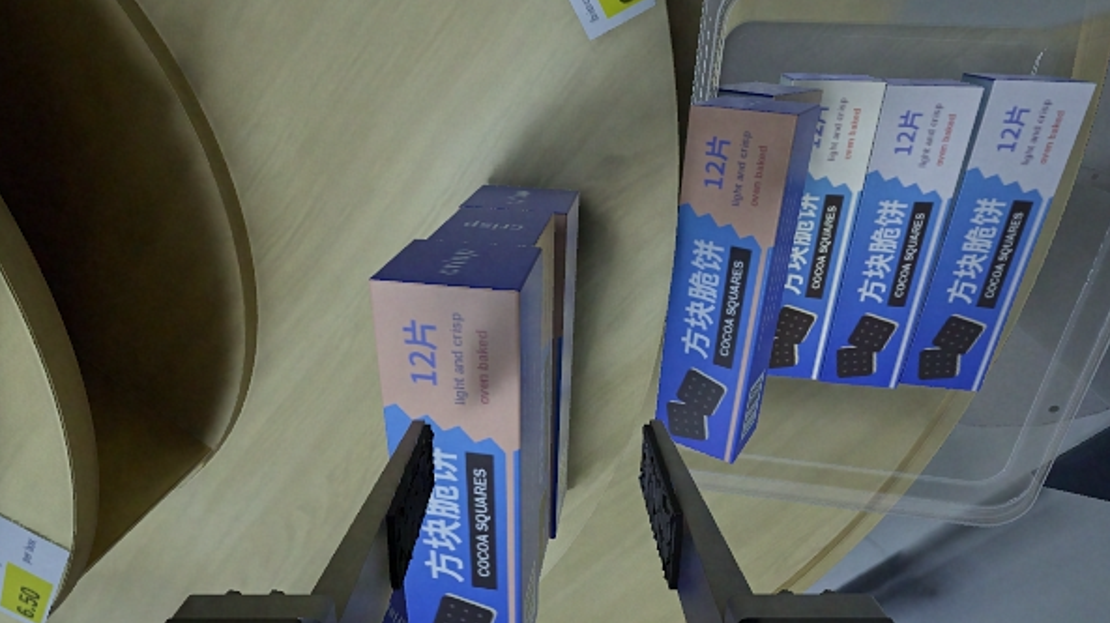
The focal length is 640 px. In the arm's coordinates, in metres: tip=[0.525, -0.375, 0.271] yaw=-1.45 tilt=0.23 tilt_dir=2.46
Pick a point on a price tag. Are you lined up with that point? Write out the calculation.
Price tag: at (8, 577)
Going straight down, the gripper lands at: (594, 263)
Gap right in the image ≈ -0.288 m
Gap up in the image ≈ -0.138 m
Image right, in the arm's axes = (cos(yaw), sin(yaw)) = (cos(-1.45), sin(-1.45)) = (0.121, -0.993)
Image up, in the arm's axes = (-sin(yaw), cos(yaw)) = (0.993, 0.121)
Move = gap right × image right + gap up × image up = -0.288 × (0.121, -0.993) + (-0.138) × (0.993, 0.121) = (-0.172, 0.269) m
Target = tip + move = (0.525, -0.375) + (-0.172, 0.269) = (0.353, -0.106) m
Length of the move = √((-0.172)² + 0.269²) = 0.319 m
Lined up (within 0.02 m)? 0.319 ≥ 0.02, so no
